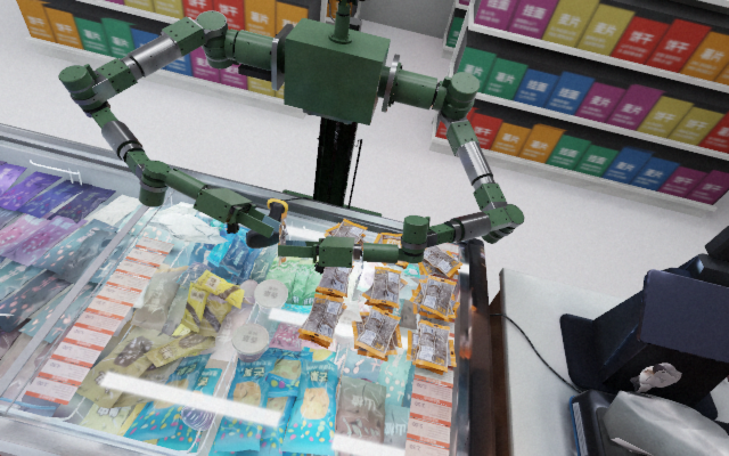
Of the packet located at 434,302 and the spot at pixel 49,438, the more remote from the camera is the packet located at 434,302.
Of the spot at pixel 351,138 and the spot at pixel 415,351, the more remote from the camera is the spot at pixel 351,138.
Of the spot at pixel 416,79 and the spot at pixel 428,220, the more remote from the camera is the spot at pixel 416,79.
Of the spot at pixel 170,151 and the spot at pixel 22,430, the more remote from the camera is the spot at pixel 170,151.
